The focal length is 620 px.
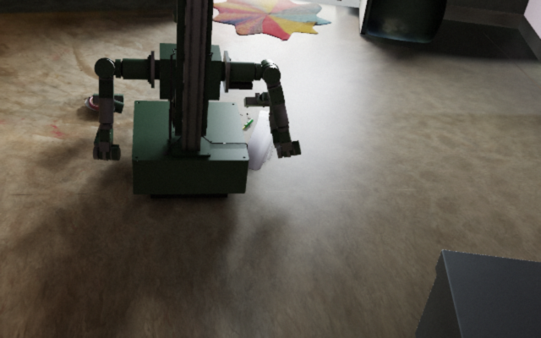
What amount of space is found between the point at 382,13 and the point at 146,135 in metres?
2.453

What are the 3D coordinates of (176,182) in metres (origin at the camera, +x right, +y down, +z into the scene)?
(-0.421, 0.062, 2.751)

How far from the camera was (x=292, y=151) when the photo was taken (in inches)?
116.97

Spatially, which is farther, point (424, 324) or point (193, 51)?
point (193, 51)

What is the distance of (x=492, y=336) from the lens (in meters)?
1.832

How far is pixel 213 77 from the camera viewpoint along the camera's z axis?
275.1 centimetres

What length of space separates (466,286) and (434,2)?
9.874 ft

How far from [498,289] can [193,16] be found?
4.804 ft

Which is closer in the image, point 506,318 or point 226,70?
point 506,318

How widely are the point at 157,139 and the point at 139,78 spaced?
11.27 inches

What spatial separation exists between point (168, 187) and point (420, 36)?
2.696 m

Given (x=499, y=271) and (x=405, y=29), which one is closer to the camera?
(x=499, y=271)

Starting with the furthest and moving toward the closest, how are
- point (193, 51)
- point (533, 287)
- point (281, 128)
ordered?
1. point (281, 128)
2. point (193, 51)
3. point (533, 287)

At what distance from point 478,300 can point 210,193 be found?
51.54 inches

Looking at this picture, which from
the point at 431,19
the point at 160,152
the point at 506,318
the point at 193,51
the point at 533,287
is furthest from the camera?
the point at 431,19

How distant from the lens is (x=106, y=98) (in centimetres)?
279.1

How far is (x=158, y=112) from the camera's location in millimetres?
2978

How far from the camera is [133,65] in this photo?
2.713m

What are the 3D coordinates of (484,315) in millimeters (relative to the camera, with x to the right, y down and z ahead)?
(660, 452, 1898)

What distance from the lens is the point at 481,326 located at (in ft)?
6.103

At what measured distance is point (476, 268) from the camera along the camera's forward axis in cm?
206.8

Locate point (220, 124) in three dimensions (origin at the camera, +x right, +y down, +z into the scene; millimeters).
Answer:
(-241, -213, 2952)

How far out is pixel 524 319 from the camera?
190.1 centimetres
